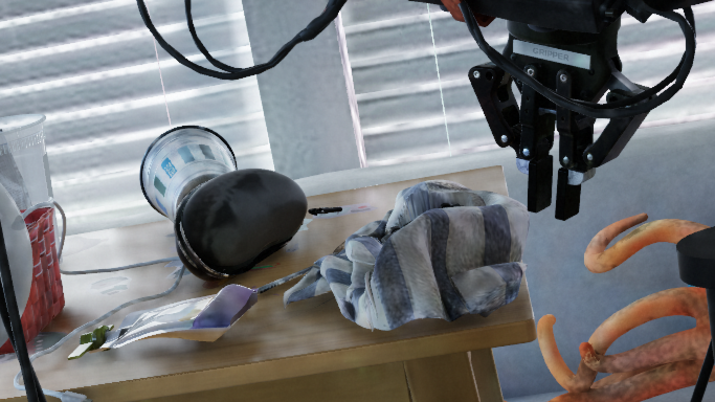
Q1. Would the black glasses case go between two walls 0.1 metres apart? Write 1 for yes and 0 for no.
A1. 1

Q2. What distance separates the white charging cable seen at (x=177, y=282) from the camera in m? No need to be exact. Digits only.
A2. 1.2

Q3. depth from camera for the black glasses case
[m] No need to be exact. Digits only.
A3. 1.2

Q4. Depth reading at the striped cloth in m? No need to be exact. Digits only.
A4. 1.0

